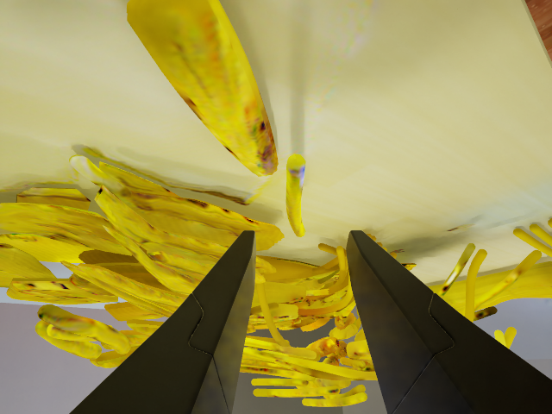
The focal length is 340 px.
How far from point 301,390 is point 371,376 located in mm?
68

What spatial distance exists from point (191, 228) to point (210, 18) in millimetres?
153

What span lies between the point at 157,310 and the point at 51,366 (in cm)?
132.4

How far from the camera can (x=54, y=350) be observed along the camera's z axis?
122.4cm

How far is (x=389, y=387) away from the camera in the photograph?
8.5 centimetres

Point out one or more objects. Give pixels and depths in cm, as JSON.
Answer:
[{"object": "thin yellow rods", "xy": [523, 234], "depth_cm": 27.7}]

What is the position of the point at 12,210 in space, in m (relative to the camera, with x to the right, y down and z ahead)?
(-0.160, 0.002, 0.204)

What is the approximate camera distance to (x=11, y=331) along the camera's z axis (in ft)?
3.825

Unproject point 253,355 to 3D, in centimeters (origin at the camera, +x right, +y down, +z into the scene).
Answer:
(-2.0, 13.0, 29.3)

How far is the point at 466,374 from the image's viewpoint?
5.8 centimetres

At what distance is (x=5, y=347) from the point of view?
3.747ft

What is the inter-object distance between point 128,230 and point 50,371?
53.76 inches

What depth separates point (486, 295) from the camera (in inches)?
10.30

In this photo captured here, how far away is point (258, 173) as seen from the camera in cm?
16.9

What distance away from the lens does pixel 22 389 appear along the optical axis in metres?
1.134

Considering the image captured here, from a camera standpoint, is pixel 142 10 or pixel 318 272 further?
pixel 318 272

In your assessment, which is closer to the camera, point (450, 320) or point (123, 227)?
point (450, 320)

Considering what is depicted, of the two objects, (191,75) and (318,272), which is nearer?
(191,75)
